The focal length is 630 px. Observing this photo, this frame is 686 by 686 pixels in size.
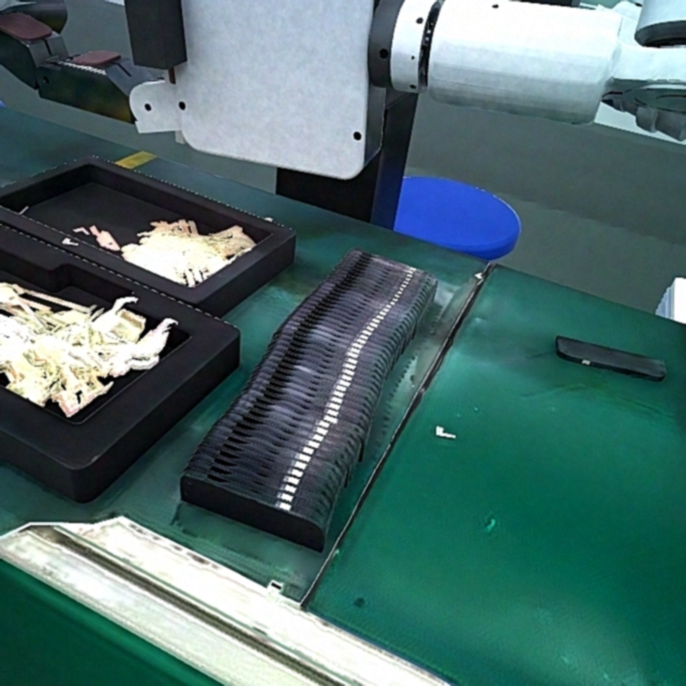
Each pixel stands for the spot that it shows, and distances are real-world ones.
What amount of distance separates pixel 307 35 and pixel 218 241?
0.18m

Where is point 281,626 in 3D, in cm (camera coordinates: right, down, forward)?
(-2.6, 12.0, 26.9)

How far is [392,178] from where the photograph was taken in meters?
0.86

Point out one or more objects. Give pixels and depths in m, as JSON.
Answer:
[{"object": "long pale edge strips", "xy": [283, 647], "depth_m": 0.264}, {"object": "dark grey wavy plate", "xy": [267, 402], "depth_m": 0.342}, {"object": "black tray", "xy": [90, 195], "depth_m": 0.524}]

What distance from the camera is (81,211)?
0.50 meters

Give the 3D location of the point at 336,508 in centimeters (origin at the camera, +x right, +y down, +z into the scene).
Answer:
(-0.4, 8.3, 31.8)

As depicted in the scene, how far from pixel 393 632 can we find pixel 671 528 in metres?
0.17

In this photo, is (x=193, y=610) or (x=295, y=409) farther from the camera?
(x=295, y=409)

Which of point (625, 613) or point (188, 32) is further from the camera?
point (188, 32)

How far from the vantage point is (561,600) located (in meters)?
0.29

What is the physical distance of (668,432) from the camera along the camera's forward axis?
393 mm

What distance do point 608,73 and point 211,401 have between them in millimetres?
268

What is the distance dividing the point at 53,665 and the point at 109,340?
0.585 ft

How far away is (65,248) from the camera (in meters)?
0.43

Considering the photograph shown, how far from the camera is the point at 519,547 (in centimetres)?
31.2

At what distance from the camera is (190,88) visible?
1.293 ft

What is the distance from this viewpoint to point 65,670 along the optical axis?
248 millimetres

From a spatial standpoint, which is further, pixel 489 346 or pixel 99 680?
pixel 489 346
